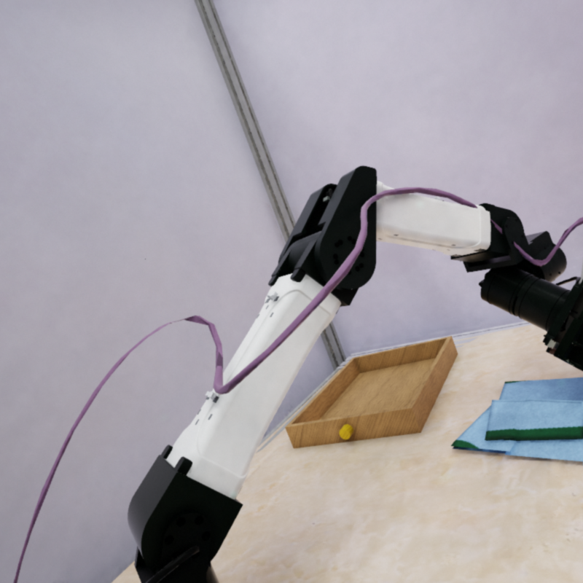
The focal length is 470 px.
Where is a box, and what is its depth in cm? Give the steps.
Position in the image: (407, 403)
Opposite edges: (297, 414), (444, 382)
Size in pixels = √((444 - 297)² + (414 - 382)²) = 150 px
Real size ≈ 25.4 cm
Depth = focal length · real size / size in pixels = 470 · 25.4 / 150 = 79.6 cm
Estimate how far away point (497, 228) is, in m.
0.57
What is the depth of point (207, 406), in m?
0.40
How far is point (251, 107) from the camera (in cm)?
110.8
